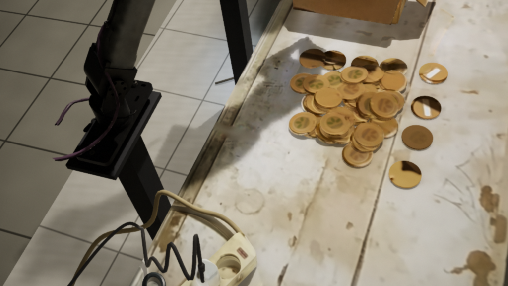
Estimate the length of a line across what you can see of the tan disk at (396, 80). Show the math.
Actual size ≈ 4.9 cm
Endpoints: (381, 79), (407, 82)
Size in the image = √((407 - 381)² + (82 - 79)²) = 26 px
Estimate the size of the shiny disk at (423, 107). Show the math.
Actual size ≈ 5.6 cm
Endpoints: (410, 107), (441, 107)
Size in the image = 441 - 410 = 31 px
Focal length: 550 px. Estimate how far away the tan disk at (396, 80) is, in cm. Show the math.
Depth = focal length × actual size / size in the image = 550 × 4.9 / 26 = 103.7 cm
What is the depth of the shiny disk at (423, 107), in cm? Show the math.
Depth = focal length × actual size / size in the image = 550 × 5.6 / 31 = 99.4 cm
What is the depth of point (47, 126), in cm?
189.1
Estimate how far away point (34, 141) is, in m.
1.857
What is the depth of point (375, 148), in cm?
97.8
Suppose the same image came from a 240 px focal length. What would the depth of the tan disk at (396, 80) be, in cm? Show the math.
Depth = focal length × actual size / size in the image = 240 × 4.9 / 26 = 45.2 cm
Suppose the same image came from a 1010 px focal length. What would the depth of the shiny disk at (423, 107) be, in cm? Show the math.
Depth = focal length × actual size / size in the image = 1010 × 5.6 / 31 = 182.5 cm
